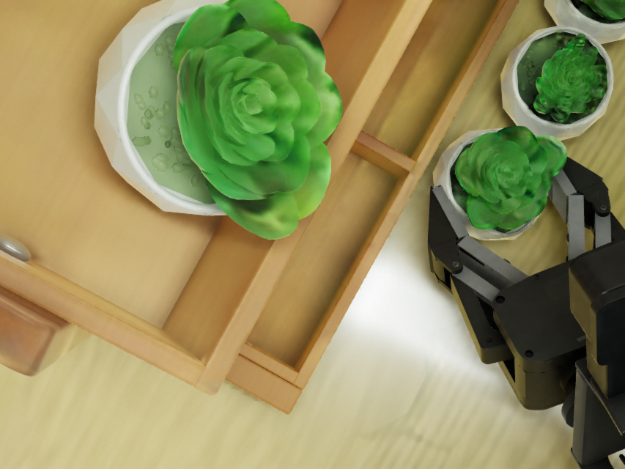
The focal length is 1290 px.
Measured point to point, the green succulent @ 538,72 and point 253,320 are 39.6 cm apart.
The photo places point 253,320 at a depth of 36.3 cm.
Relative to the camera, point 103,211 sits at a depth of 39.0 cm.
Seen from the camera, the green succulent @ 538,72 lies at a depth of 71.4 cm.
Seen from the camera, point 304,458 lies at a depth of 74.2 cm.
The vector from point 501,379 to point 439,365 has a length of 3.7 cm.
